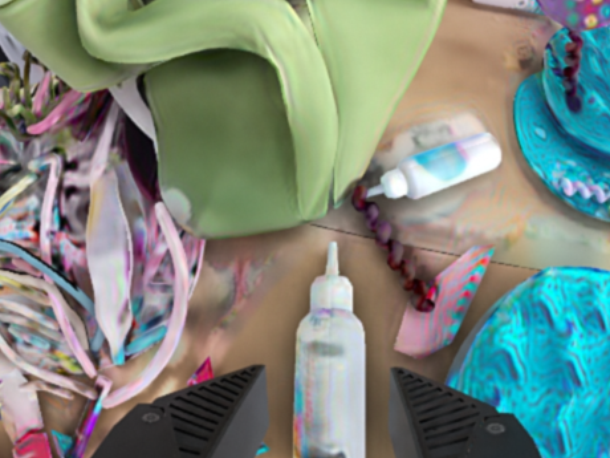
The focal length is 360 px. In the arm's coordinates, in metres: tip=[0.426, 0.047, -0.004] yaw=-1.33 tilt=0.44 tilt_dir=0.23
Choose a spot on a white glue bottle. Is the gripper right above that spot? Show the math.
White glue bottle: pixel (336, 379)
Spot straight below the gripper: (329, 396)
Offset right in the image: about 0.003 m
Offset up in the image: about 0.008 m
Image right, in the arm's axes = (cos(yaw), sin(yaw)) = (cos(-1.33), sin(-1.33)) = (0.238, -0.971)
Image up, in the arm's axes = (-sin(yaw), cos(yaw)) = (0.971, 0.238)
Move = offset right * image right + offset up * image up = 0.003 * (0.238, -0.971) + 0.008 * (0.971, 0.238) = (0.008, -0.001) m
Target = tip + move = (0.426, 0.047) + (0.008, -0.001) = (0.434, 0.046) m
Distance to move = sqrt(0.008^2 + (-0.001)^2) = 0.008 m
Lined up (within 0.02 m)? 0.008 < 0.02, so yes
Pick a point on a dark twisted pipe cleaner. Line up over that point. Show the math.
Dark twisted pipe cleaner: pixel (357, 201)
Spot straight below the gripper: (329, 396)
Offset right in the image: about 0.013 m
Offset up in the image: about 0.096 m
Image right, in the arm's axes = (cos(yaw), sin(yaw)) = (cos(-1.33), sin(-1.33)) = (0.238, -0.971)
Image up, in the arm's axes = (-sin(yaw), cos(yaw)) = (0.971, 0.238)
Move = offset right * image right + offset up * image up = 0.013 * (0.238, -0.971) + 0.096 * (0.971, 0.238) = (0.096, 0.010) m
Target = tip + move = (0.426, 0.047) + (0.096, 0.010) = (0.522, 0.057) m
Distance to move = sqrt(0.096^2 + 0.010^2) = 0.097 m
Lined up before the move (within 0.02 m)? 0.097 >= 0.02, so no
